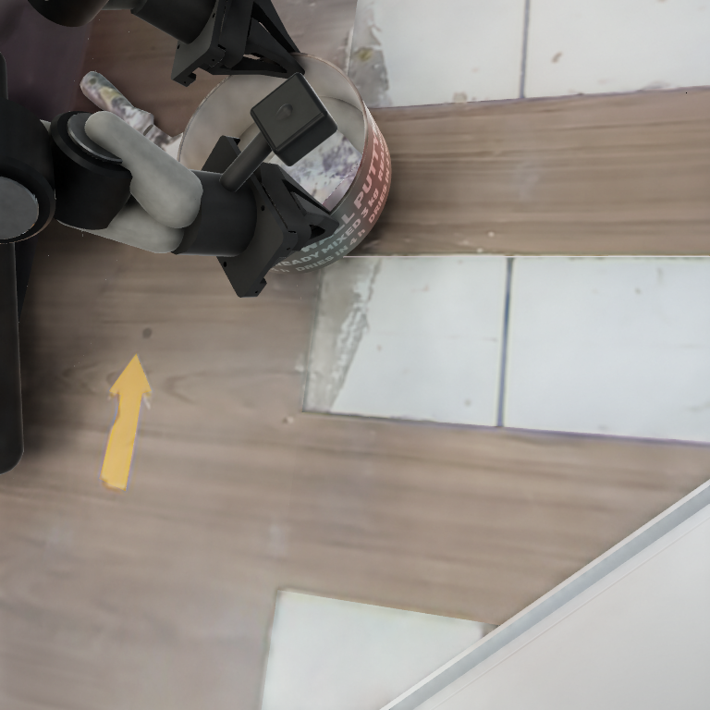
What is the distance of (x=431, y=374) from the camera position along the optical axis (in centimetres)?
62.5

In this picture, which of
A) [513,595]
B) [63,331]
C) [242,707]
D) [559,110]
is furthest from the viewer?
[63,331]

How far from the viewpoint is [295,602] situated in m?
0.611

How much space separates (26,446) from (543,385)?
51.0 centimetres

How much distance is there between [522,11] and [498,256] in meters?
0.249

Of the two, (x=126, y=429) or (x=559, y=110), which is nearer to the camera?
(x=559, y=110)

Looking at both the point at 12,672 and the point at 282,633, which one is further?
the point at 12,672

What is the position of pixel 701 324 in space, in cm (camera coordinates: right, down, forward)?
(27.3, -2.4, 56.9)

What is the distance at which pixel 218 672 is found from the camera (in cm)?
61.3

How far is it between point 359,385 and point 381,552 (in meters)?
0.144

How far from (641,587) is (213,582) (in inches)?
19.92

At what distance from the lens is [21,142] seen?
0.388 m

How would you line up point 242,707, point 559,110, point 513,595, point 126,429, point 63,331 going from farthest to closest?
point 63,331, point 126,429, point 559,110, point 242,707, point 513,595

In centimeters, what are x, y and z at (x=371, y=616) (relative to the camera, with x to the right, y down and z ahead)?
(1.3, 21.3, 59.0)

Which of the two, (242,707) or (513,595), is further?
(242,707)

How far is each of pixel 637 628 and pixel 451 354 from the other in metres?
0.501

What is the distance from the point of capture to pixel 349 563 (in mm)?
603

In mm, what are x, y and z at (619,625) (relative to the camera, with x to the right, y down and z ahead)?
(54, 55, 147)

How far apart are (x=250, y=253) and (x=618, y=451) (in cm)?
31.9

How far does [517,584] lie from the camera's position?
1.837 feet

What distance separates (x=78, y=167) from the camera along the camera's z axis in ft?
1.378

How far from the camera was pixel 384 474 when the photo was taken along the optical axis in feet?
2.012

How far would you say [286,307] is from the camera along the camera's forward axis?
2.235 feet
